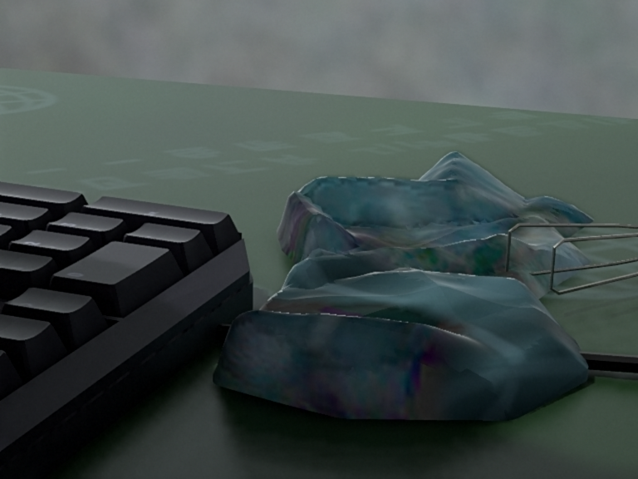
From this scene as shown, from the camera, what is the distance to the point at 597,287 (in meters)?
0.44

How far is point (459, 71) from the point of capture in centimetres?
232.2

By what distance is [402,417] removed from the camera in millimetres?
342

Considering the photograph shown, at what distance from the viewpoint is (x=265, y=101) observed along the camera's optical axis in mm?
703

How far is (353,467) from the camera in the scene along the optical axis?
12.47 inches

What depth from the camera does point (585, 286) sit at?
1.379 ft

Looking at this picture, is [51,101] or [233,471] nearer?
[233,471]

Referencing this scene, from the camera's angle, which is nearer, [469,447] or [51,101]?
[469,447]

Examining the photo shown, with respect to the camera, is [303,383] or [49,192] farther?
[49,192]

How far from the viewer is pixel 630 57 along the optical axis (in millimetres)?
2244

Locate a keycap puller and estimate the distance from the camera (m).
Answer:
(576, 269), 0.436 m

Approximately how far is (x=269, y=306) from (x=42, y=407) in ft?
0.27

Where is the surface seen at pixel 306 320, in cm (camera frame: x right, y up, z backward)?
(-0.3, -1.6, -34.6)

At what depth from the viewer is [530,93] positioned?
7.538 ft

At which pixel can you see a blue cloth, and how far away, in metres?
(451, 314), 0.372 metres

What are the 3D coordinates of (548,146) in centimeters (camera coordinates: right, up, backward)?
(8.2, 3.3, -61.7)

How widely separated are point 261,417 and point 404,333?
3.3 cm

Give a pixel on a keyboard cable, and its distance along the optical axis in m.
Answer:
(615,363), 0.368 m

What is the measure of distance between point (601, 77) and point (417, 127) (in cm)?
165.4

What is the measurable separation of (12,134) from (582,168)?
0.674 feet
